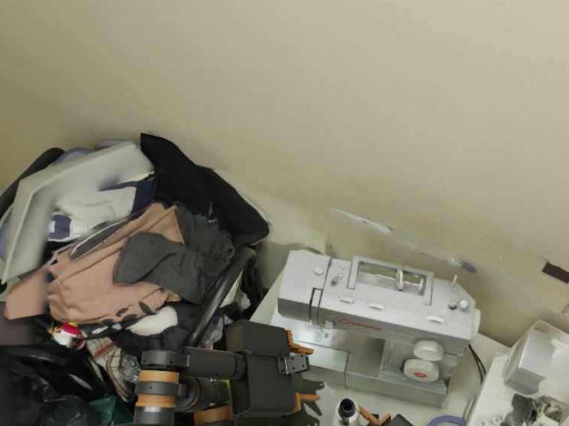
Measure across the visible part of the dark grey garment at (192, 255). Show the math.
Actual span: about 23.4 cm
Edges: (127, 238), (229, 265)
Span in the image = sqrt((229 - 127)^2 + (265 - 238)^2) = 106 px
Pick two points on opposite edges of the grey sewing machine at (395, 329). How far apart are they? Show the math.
Actual span: about 36.7 cm
Edges: (277, 303), (467, 346)
Span in the image = sqrt((467 - 277)^2 + (346 - 303)^2) = 195 px
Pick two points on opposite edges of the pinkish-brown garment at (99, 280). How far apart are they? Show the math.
Actual span: about 19.9 cm
Edges: (80, 240), (119, 321)
Span in the image = sqrt((119 - 80)^2 + (321 - 240)^2) = 90 px
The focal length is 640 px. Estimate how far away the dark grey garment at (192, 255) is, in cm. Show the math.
Distance from the camera = focal length * actual span / span in the image = 640 * 23.4 / 106 = 141.3 cm
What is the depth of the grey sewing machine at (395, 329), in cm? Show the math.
Distance from the camera = focal length * actual span / span in the image = 640 * 36.7 / 195 = 120.5 cm
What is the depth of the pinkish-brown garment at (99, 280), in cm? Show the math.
Distance from the camera = focal length * actual span / span in the image = 640 * 19.9 / 90 = 141.5 cm
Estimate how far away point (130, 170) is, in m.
1.497
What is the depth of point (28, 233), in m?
1.395
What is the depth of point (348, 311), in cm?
119.5
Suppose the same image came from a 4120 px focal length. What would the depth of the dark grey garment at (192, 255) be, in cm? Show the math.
Distance from the camera = focal length * actual span / span in the image = 4120 * 23.4 / 106 = 909.5 cm
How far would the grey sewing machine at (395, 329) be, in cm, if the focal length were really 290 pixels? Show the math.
Distance from the camera = focal length * actual span / span in the image = 290 * 36.7 / 195 = 54.6 cm
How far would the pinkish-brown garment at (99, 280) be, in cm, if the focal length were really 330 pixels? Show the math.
Distance from the camera = focal length * actual span / span in the image = 330 * 19.9 / 90 = 73.0 cm
